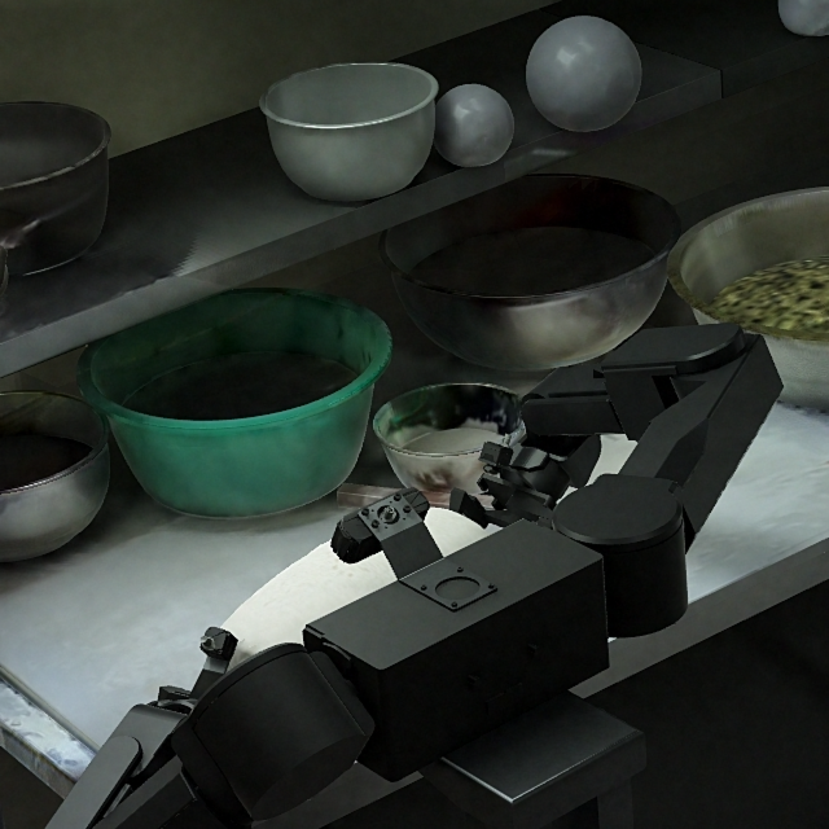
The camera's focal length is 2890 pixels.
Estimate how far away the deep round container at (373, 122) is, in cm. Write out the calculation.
True size: about 19.2 cm
Opposite edges: (268, 130), (433, 130)
Size in pixels = 433 - 268 = 165 px
Distance from the camera = focal length * true size / size in pixels = 2890 * 19.2 / 165 = 336.3 cm
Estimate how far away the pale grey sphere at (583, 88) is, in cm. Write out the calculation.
True size: about 13.9 cm
Opposite edges: (583, 15), (583, 131)
Size in pixels = 131 - 15 = 116 px
Distance from the camera = focal length * true size / size in pixels = 2890 * 13.9 / 116 = 346.3 cm
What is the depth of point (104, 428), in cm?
333.3
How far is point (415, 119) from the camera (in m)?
3.315
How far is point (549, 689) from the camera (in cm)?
259.9
